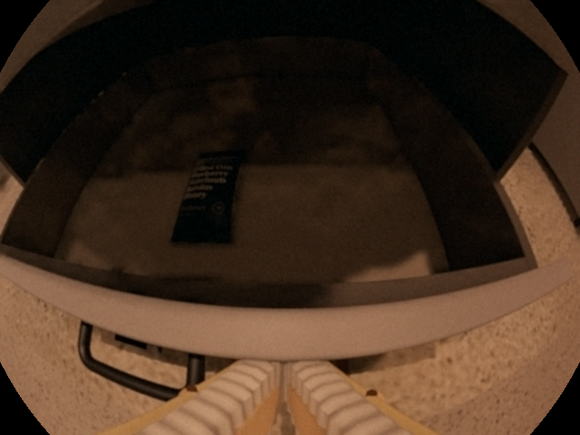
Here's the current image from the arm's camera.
Shift the hand to face the spot at 412,200: how much over and up or down? [cm]
=> right 14.2 cm / up 9.4 cm
Give the sideways, vertical and forward/back distances from the fingertips to the blueberry fruit bar at 215,179. [cm]
=> left 7.6 cm / up 11.4 cm / forward 12.9 cm
How far is the drawer at 324,224 from the end of the gripper fingers? [cm]
=> 14.1 cm
